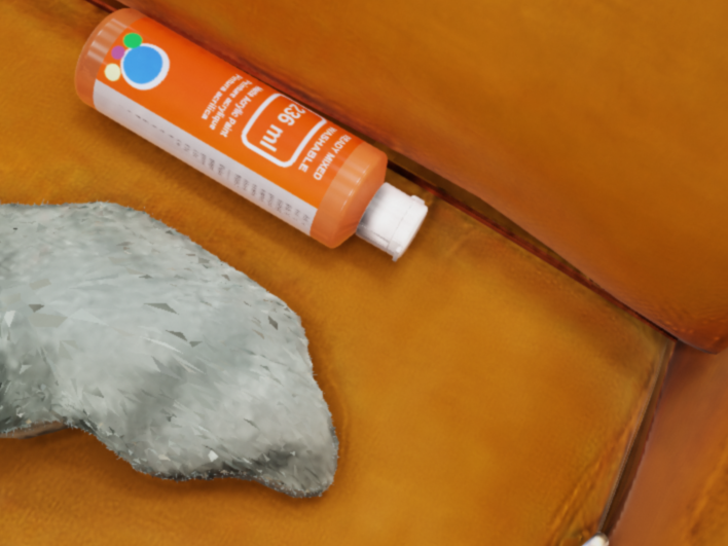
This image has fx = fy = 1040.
How far away does the spot at pixel x=7, y=283 sit from the point where this was shot? (Unit: centimeters)
Roughly 38.5 centimeters

Given the spot at pixel x=24, y=81 and the spot at pixel x=242, y=534, return the one farther from the camera.
The spot at pixel x=24, y=81

Assess if the spot at pixel x=300, y=233 is at a larger distance from the camera than the spot at pixel x=76, y=396.
Yes

What's the distance from my viewpoint to the orange bottle at x=316, y=201? (Unit: centimeters)
Roughly 43.5 centimeters

